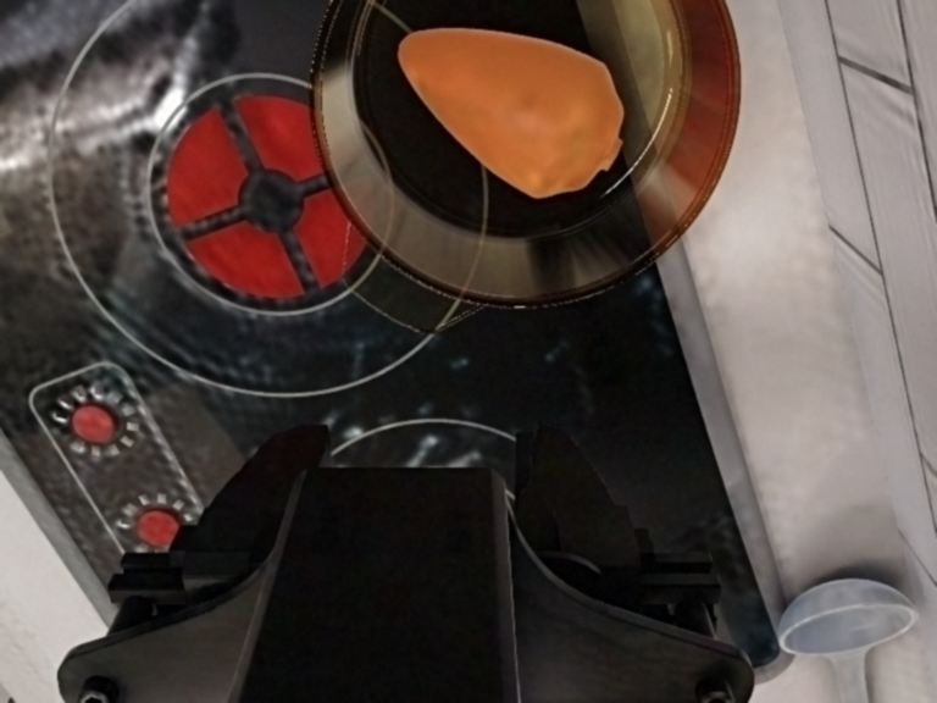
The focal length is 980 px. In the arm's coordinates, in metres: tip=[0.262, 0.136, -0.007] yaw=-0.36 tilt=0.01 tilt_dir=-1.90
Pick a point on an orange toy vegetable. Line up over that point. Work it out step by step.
Orange toy vegetable: pixel (471, 79)
Where the gripper would land: (434, 345)
Offset right in the image ≈ 0.009 m
Offset up in the image ≈ 0.073 m
Image right, in the arm's axes = (cos(yaw), sin(yaw)) = (cos(-0.36), sin(-0.36)) = (0.936, -0.352)
Image up, in the arm's axes = (-sin(yaw), cos(yaw)) = (0.352, 0.936)
Move = offset right × image right + offset up × image up = 0.009 × (0.936, -0.352) + 0.073 × (0.352, 0.936) = (0.034, 0.065) m
New position = tip + move = (0.262, 0.136) + (0.034, 0.065) = (0.296, 0.201) m
Distance to move = √(0.034² + 0.065²) = 0.073 m
Lined up before moving (within 0.02 m)? 0.073 ≥ 0.02, so no
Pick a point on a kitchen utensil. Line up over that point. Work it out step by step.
Kitchen utensil: pixel (827, 632)
Where the gripper would land: (434, 345)
Offset right in the image ≈ 0.119 m
Offset up in the image ≈ -0.096 m
Image right, in the arm's axes = (cos(yaw), sin(yaw)) = (cos(-0.36), sin(-0.36)) = (0.936, -0.352)
Image up, in the arm's axes = (-sin(yaw), cos(yaw)) = (0.352, 0.936)
Move = offset right × image right + offset up × image up = 0.119 × (0.936, -0.352) + (-0.096) × (0.352, 0.936) = (0.078, -0.132) m
New position = tip + move = (0.262, 0.136) + (0.078, -0.132) = (0.340, 0.004) m
Distance to move = √(0.078² + (-0.132)²) = 0.153 m
Lined up before moving (within 0.02 m)? 0.153 ≥ 0.02, so no
